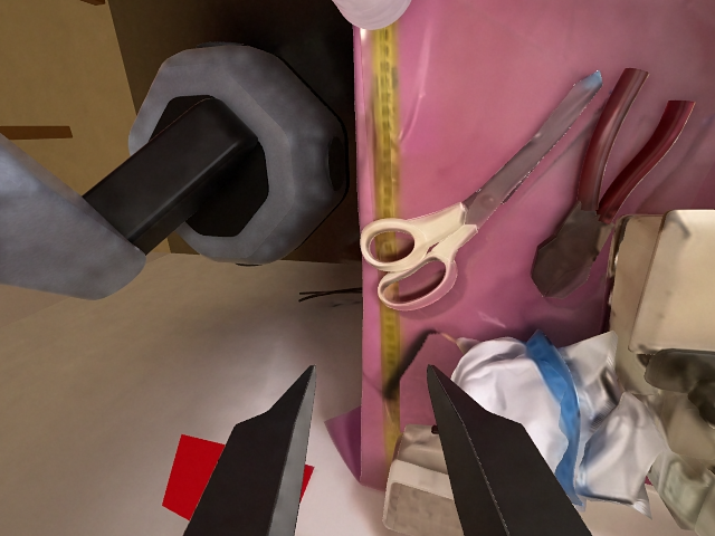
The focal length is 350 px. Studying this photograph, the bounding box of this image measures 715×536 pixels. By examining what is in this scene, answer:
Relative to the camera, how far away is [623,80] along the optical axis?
21.7 cm

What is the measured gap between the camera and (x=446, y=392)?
0.084 meters

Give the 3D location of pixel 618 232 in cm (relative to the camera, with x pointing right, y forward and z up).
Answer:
(18.3, 24.4, 2.5)

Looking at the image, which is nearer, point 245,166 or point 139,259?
point 139,259

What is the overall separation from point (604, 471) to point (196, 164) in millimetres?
773

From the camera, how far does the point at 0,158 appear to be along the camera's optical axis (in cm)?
35.9

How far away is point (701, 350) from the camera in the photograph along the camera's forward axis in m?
0.188

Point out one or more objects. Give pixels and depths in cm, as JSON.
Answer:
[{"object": "blue strip", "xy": [572, 414], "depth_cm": 23.4}, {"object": "crumpled white cloth", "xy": [612, 459], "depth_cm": 22.1}, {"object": "cream handled scissors", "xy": [468, 213], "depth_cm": 27.3}, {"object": "red handled pliers", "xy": [590, 216], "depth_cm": 24.8}]

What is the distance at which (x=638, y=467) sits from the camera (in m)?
0.212

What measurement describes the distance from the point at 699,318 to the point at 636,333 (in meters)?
0.029

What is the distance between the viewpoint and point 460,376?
0.284 metres

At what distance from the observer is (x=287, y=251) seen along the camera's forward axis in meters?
1.022

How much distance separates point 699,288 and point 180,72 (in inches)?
37.30

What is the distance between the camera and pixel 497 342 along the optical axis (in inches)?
11.28

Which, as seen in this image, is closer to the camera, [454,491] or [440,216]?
[454,491]

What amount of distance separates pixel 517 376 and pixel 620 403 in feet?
0.204

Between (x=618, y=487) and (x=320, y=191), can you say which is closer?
(x=618, y=487)

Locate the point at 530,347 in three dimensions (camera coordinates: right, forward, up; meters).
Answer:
(0.133, 0.269, -0.062)
